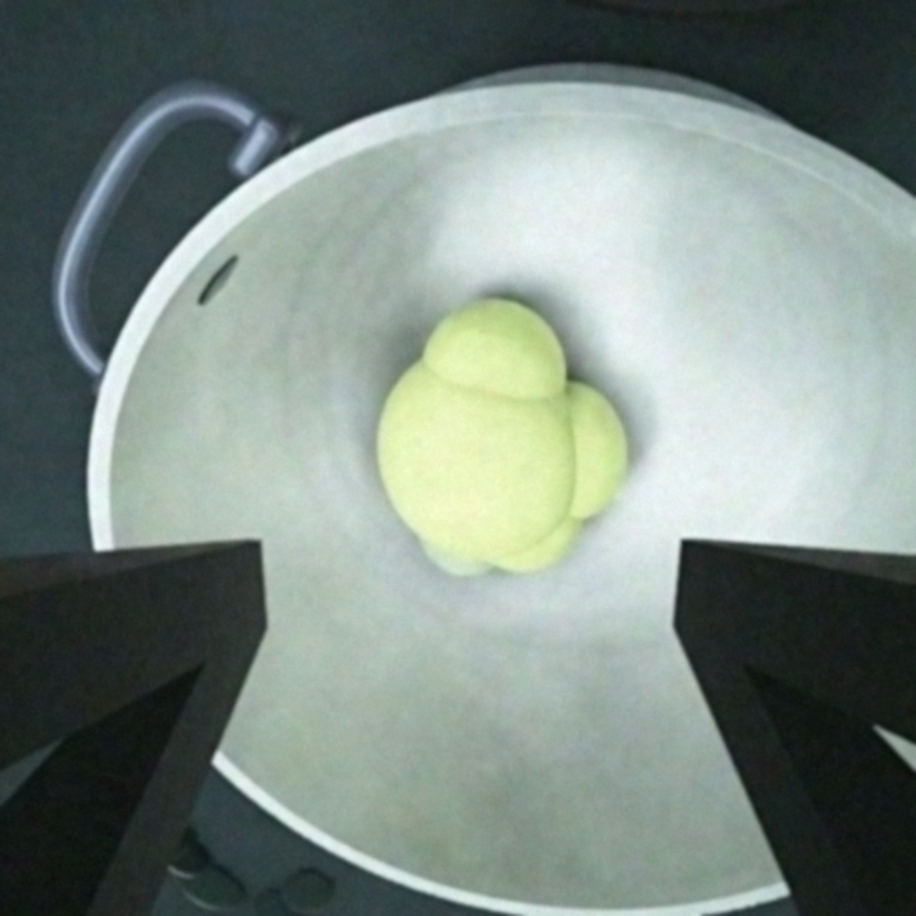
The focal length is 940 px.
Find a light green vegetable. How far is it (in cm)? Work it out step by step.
Pixel: (533, 468)
Edge pixels: (423, 358), (570, 546)
Size in the image = √((570 − 423)² + (546 − 358)²) = 239 px
Physical size ≈ 4.0 cm
Distance from the camera = focal length × physical size ÷ size in the image = 940 × 4.0 ÷ 239 = 15.7 cm
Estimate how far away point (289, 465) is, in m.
0.164
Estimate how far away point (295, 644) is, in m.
0.152
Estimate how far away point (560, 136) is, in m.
0.139
